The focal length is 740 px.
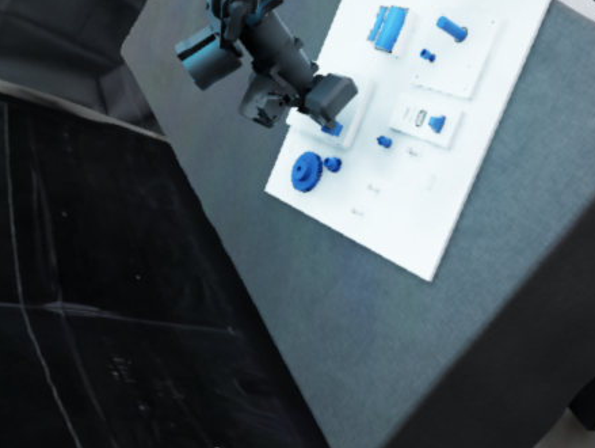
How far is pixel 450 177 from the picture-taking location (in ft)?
2.98

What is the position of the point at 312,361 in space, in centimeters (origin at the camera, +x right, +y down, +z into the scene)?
(2.1, 19.0, 102.8)

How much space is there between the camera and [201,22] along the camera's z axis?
4.904 feet

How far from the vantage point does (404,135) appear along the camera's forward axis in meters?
0.99

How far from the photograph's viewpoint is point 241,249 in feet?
3.97

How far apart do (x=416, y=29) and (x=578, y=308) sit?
0.44m

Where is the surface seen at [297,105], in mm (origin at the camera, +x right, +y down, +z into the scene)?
(1, -162, 1016)

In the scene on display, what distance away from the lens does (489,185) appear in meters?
0.87

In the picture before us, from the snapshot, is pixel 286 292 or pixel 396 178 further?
pixel 286 292

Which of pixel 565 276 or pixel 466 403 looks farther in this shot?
pixel 466 403

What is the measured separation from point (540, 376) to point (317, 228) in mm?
372

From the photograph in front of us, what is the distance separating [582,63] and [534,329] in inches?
12.42

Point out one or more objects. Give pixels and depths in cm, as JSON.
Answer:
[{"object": "large blue gear", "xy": [302, 181], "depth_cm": 110.9}]

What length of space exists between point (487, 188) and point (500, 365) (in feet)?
0.72

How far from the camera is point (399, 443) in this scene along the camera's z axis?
908mm

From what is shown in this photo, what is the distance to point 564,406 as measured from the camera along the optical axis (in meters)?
1.03

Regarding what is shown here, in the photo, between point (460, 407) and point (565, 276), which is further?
point (460, 407)

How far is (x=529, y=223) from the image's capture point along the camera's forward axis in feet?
2.67
